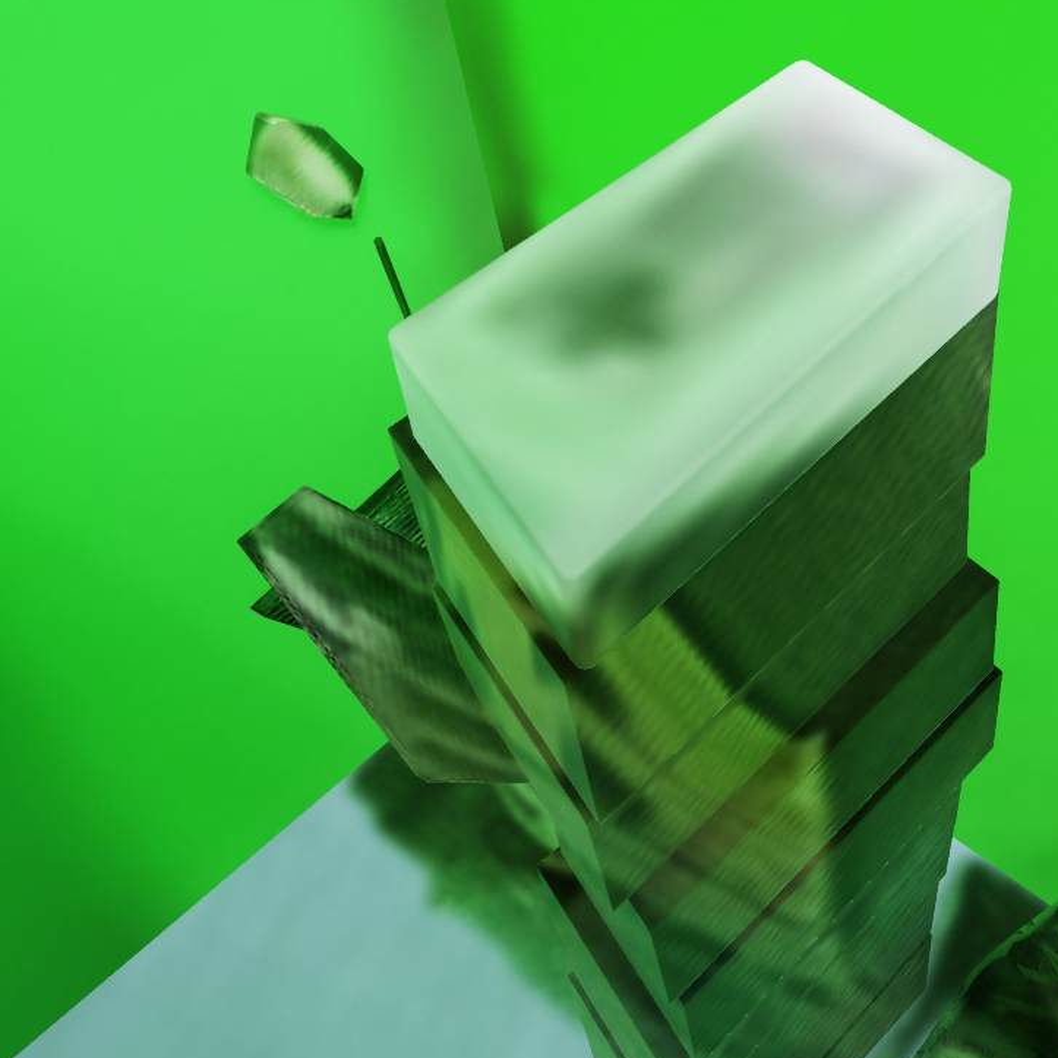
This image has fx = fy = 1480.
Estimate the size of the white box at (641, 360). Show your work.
Real size ≈ 18.1 cm
Opposite edges: (471, 517), (905, 118)
Size in pixels = √((905 - 471)² + (517 - 118)²) = 590 px
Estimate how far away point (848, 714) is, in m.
0.557
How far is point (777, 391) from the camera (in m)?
0.407
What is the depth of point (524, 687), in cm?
47.3
